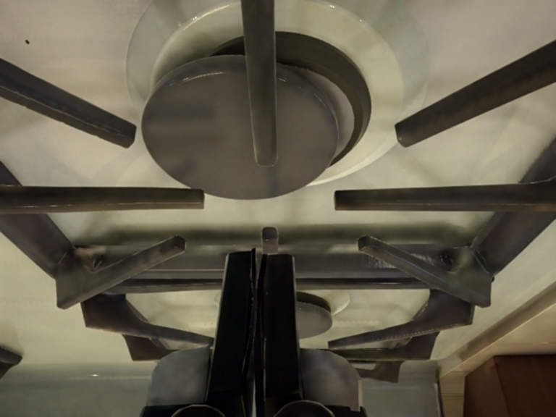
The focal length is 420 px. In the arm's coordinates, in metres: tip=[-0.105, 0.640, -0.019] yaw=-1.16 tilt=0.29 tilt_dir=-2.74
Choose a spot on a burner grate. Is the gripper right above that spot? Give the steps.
Burner grate: at (47, 242)
Where the gripper would land: (264, 116)
Offset right in the image ≈ -0.114 m
Offset up in the image ≈ -0.088 m
Image right, in the arm's axes = (cos(yaw), sin(yaw)) = (cos(-1.16), sin(-1.16)) = (0.399, -0.917)
Image up, in the arm's axes = (-sin(yaw), cos(yaw)) = (0.917, 0.399)
Move = offset right * image right + offset up * image up = -0.114 * (0.399, -0.917) + (-0.088) * (0.917, 0.399) = (-0.126, 0.069) m
New position = tip + move = (-0.105, 0.640) + (-0.126, 0.069) = (-0.231, 0.709) m
Distance to move = sqrt((-0.126)^2 + 0.069^2) = 0.144 m
Lined up (within 0.02 m)? 0.144 >= 0.02, so no
